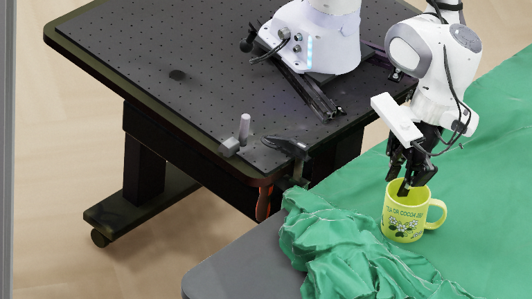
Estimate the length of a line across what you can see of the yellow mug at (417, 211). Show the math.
Physical span ≈ 12.2 cm
Opposite edges: (383, 207), (446, 216)
Span in pixels = √((446 − 383)² + (216 − 207)²) = 64 px
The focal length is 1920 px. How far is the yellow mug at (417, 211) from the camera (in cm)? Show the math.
Distance from the camera = focal length × physical span ÷ span in pixels = 1920 × 12.2 ÷ 64 = 366.0 cm
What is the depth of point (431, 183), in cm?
379.8
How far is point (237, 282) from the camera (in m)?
3.537
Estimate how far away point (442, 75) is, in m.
3.479
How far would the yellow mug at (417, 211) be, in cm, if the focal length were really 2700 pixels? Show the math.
Distance from the camera = focal length × physical span ÷ span in pixels = 2700 × 12.2 ÷ 64 = 514.7 cm
